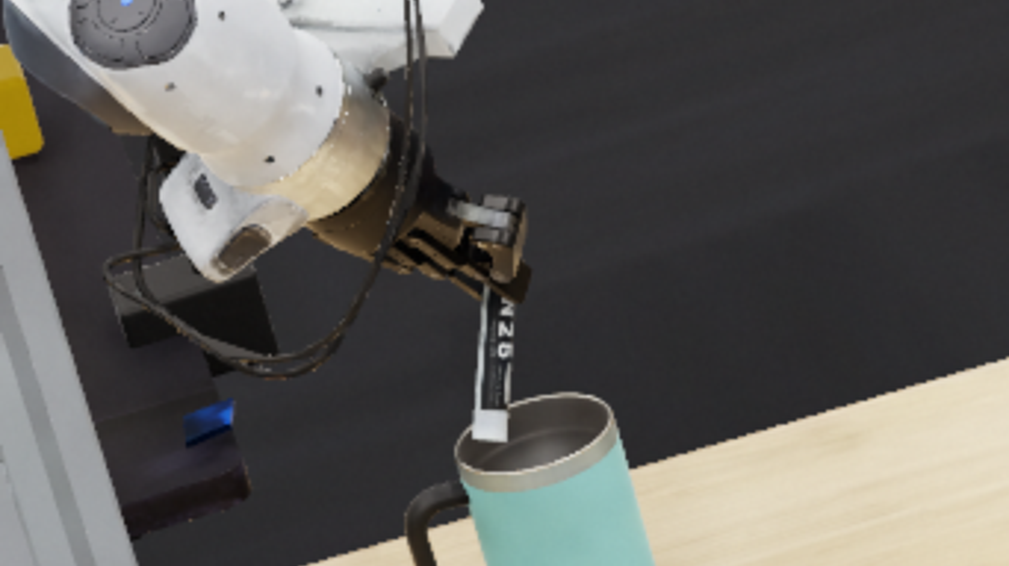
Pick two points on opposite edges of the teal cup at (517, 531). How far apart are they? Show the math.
True size ≈ 12.6 cm
Opposite edges: (413, 561), (637, 498)
Size in pixels = √((637 - 413)² + (561 - 498)²) = 233 px
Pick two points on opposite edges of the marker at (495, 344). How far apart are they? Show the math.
True size ≈ 7.8 cm
Opposite edges: (489, 438), (499, 294)
Size in pixels = √((499 - 489)² + (438 - 294)²) = 144 px
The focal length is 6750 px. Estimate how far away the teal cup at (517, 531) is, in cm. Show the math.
Distance = focal length · true size / size in pixels = 6750 · 12.6 / 233 = 365.0 cm
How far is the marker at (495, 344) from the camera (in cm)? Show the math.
Distance = focal length · true size / size in pixels = 6750 · 7.8 / 144 = 365.6 cm
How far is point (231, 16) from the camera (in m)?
3.380
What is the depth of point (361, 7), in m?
3.535
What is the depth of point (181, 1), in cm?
336.4
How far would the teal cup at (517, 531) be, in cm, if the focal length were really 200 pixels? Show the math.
Distance = focal length · true size / size in pixels = 200 · 12.6 / 233 = 10.8 cm
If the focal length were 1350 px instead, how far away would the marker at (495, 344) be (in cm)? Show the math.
Distance = focal length · true size / size in pixels = 1350 · 7.8 / 144 = 73.1 cm
